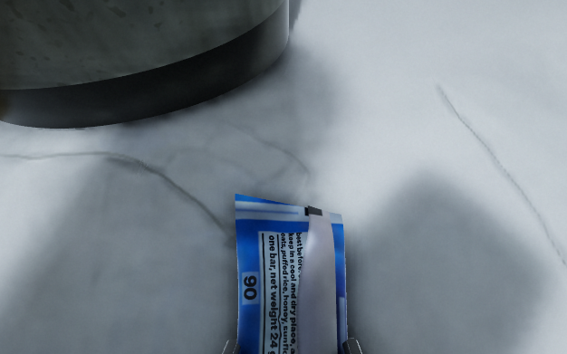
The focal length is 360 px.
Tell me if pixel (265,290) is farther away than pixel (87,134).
no

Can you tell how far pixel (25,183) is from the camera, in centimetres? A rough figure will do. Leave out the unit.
19

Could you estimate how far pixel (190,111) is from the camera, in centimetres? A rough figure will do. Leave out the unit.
20

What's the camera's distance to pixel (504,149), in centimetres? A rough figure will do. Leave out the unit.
18

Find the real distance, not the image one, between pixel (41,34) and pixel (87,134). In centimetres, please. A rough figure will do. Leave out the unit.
7

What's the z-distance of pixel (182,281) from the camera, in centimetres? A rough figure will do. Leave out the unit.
16

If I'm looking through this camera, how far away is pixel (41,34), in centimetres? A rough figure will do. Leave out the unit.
14

